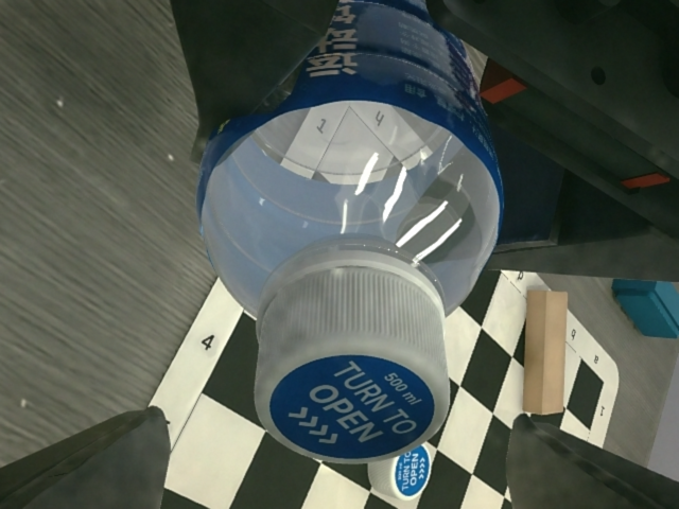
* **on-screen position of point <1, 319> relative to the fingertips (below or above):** Above
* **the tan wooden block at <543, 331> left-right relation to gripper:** Right
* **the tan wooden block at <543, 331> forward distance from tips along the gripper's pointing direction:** 22.6 cm
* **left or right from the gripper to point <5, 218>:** Left
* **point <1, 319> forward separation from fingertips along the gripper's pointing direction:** 9.2 cm
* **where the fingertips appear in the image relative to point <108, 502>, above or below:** Above
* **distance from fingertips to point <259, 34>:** 5.8 cm
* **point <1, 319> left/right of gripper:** Left
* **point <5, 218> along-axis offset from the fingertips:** 11.4 cm
